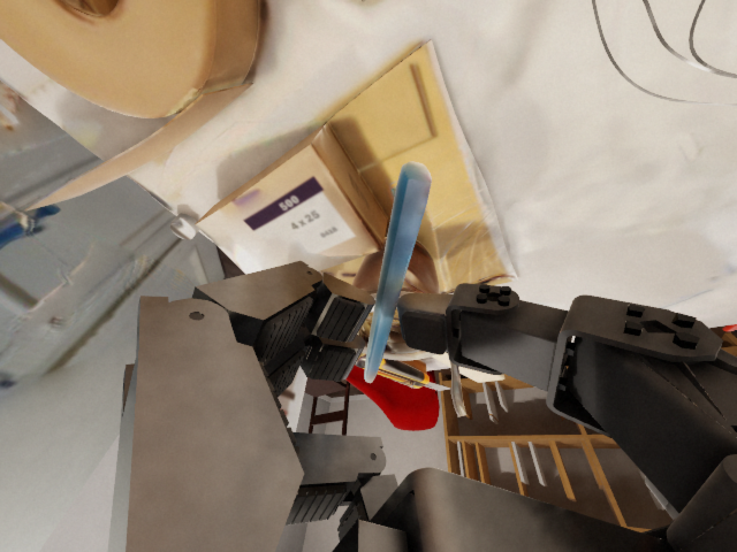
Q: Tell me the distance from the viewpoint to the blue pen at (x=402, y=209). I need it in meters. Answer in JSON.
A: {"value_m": 0.073}
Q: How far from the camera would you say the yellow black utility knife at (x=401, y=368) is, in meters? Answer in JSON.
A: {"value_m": 0.387}
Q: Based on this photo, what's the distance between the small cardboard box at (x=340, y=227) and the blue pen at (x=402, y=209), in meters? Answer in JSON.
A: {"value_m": 0.126}
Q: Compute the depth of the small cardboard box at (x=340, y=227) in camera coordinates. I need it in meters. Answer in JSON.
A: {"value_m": 0.193}
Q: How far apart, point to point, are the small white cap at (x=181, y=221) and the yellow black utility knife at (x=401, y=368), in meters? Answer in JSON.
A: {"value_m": 0.346}
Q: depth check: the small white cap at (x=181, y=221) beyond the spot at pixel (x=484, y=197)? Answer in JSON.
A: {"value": true}
